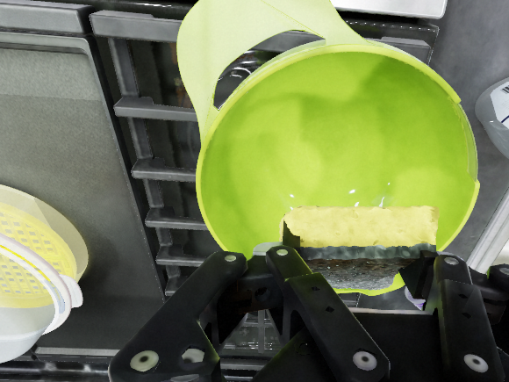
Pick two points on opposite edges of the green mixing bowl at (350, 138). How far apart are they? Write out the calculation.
Physical span ~ 14.8 cm
Edges: (195, 112), (460, 100)
Span in the image = sqrt((460 - 195)**2 + (112 - 100)**2) = 265 px
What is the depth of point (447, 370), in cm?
7.5
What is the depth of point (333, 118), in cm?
26.7
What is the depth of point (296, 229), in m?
0.143
